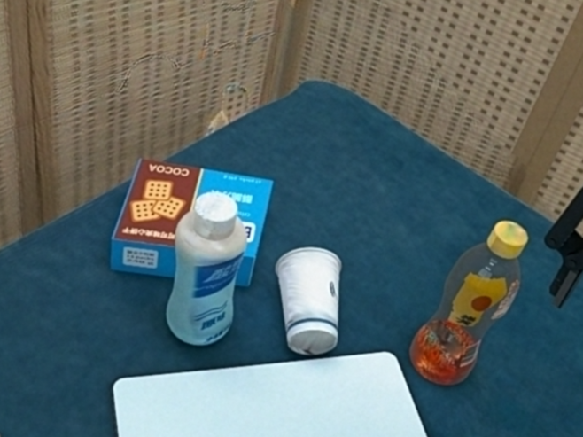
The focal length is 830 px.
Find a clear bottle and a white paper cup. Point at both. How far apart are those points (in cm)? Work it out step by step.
Clear bottle: pixel (450, 345), depth ≈ 84.6 cm
White paper cup: pixel (304, 303), depth ≈ 85.5 cm
Gap across the image ≈ 15.5 cm
Depth gap = 85.5 - 84.6 = 0.9 cm
Total distance = √(gap across the image² + depth gap²) = √(15.5² + 0.9²) = 15.5 cm
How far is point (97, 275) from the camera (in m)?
0.898
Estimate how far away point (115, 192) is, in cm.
99.2
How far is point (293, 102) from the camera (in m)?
1.189
